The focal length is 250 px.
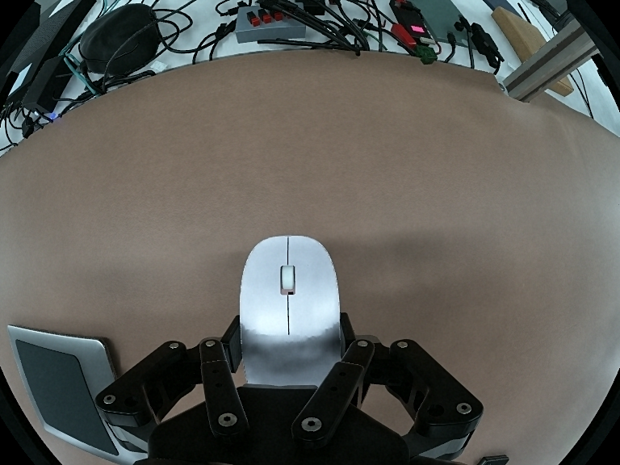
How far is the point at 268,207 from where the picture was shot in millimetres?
225

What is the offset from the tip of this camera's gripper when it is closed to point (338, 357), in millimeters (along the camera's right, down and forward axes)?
(29, 12, -24)

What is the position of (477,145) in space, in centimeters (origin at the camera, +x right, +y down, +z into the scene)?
(20.8, -10.8, 24.6)

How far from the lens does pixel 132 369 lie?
3.02 inches

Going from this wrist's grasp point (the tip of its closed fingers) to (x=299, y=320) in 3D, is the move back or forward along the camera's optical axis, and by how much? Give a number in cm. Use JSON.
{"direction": "back", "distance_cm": 2.5}

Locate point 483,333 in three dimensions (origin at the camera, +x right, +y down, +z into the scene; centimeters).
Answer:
(20.6, 11.9, 22.7)

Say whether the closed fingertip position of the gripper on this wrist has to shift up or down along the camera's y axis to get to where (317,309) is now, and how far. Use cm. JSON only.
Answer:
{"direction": "up", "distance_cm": 1.8}

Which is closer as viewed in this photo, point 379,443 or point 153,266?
point 379,443

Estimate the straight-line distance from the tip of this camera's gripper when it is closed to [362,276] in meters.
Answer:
0.09

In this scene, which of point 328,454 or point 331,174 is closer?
point 328,454

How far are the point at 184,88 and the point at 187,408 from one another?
0.36m

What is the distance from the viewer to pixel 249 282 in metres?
0.14

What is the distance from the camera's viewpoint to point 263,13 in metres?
0.22

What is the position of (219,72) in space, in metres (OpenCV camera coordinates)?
(-0.106, -0.188, 0.235)

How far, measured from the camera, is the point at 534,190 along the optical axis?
248 millimetres

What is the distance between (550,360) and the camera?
0.754ft

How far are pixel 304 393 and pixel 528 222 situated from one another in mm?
346

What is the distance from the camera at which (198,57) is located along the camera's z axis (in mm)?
242

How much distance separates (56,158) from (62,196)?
7.2 centimetres

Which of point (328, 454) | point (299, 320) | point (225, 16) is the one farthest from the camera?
point (225, 16)

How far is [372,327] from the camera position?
221mm

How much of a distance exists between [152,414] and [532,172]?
45.4 centimetres

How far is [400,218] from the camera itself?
0.23 meters

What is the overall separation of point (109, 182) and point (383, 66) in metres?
0.35

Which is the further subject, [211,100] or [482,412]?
[211,100]

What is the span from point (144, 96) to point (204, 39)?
0.354 ft

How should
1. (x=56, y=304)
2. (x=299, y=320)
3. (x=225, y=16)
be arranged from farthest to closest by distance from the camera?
(x=225, y=16) → (x=56, y=304) → (x=299, y=320)
